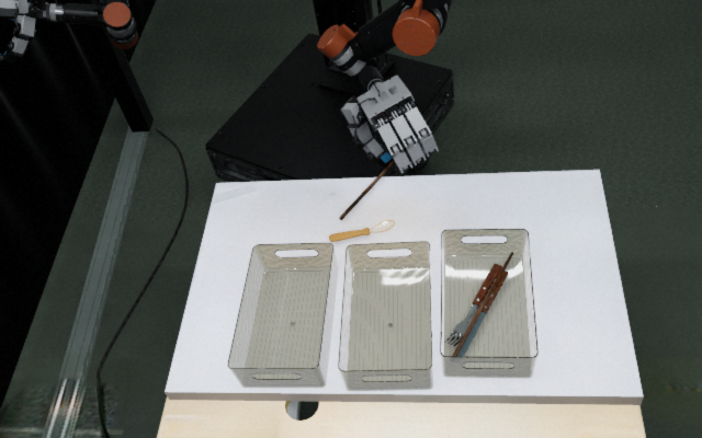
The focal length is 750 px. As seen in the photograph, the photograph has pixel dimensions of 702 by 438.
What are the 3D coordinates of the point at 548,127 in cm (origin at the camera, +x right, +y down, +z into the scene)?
(67.1, -31.0, 254.2)

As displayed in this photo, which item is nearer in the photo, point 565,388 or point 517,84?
point 565,388

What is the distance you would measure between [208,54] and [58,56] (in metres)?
0.680

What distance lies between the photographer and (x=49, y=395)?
83.47 inches

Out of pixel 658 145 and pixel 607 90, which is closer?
pixel 658 145

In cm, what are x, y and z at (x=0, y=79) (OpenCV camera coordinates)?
(-103.2, -41.2, 221.0)

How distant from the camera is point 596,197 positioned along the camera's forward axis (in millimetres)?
1465

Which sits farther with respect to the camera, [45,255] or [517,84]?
[517,84]

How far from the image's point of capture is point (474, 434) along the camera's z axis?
1219mm

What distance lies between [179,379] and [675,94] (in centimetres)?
200.7

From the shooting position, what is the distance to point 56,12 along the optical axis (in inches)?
69.95

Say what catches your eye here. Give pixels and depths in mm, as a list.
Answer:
- knife (484, 311): 1318 mm
- orange utensil (335, 237): 1474 mm
- fork (460, 327): 1308 mm
- clear bin (513, 324): 1302 mm

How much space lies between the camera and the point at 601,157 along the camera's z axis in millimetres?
2425

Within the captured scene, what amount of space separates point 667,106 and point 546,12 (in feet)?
2.201

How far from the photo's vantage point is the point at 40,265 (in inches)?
91.71

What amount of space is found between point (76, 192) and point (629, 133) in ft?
6.164

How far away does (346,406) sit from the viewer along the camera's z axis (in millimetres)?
1280

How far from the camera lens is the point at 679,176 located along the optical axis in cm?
233.0
